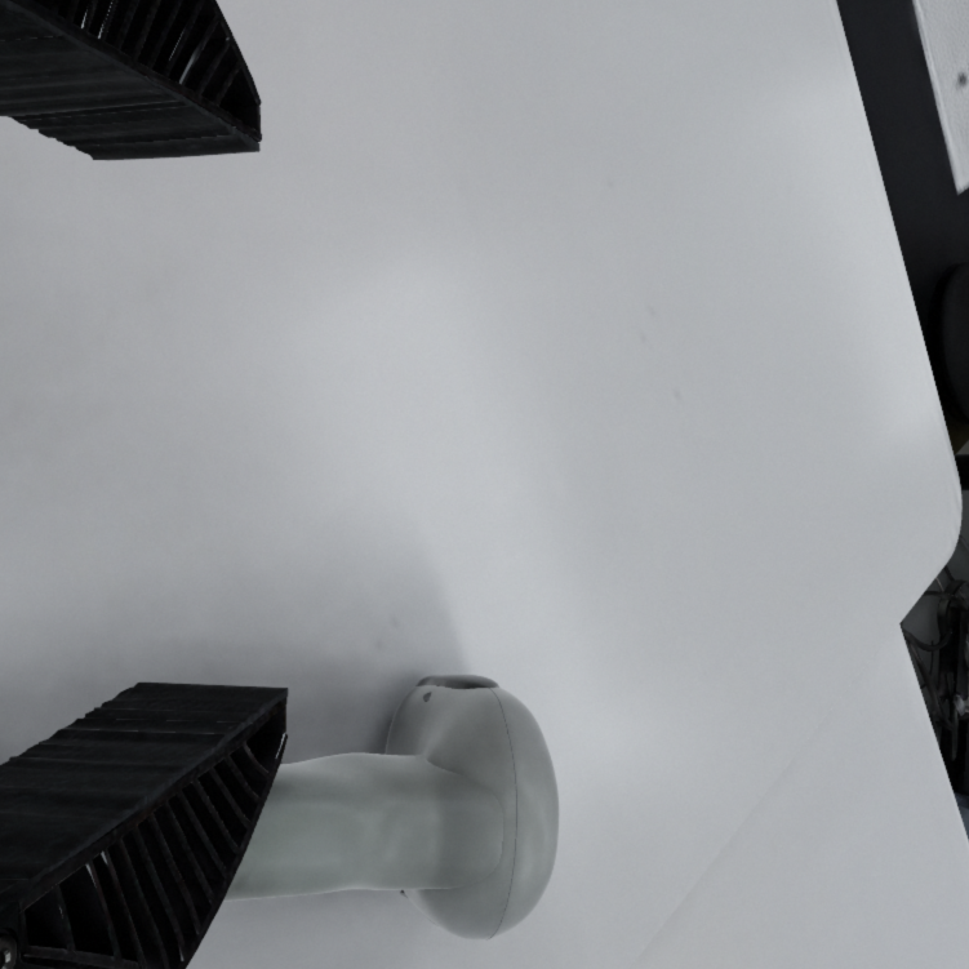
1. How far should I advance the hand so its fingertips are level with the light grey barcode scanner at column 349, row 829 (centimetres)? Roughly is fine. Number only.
8
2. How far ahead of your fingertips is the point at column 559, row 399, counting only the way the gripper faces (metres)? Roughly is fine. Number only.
0.24
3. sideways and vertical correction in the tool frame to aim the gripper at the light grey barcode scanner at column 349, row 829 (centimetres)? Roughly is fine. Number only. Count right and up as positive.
-1, -10
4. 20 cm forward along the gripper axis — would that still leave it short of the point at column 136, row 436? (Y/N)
N
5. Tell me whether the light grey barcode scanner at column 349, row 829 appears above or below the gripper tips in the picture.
below
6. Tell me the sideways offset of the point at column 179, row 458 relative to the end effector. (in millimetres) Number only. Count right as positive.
-77
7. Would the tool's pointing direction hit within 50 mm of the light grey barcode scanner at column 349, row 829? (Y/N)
N
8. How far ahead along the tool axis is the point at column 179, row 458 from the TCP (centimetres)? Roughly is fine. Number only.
11
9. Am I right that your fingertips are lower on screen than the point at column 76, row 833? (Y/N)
N
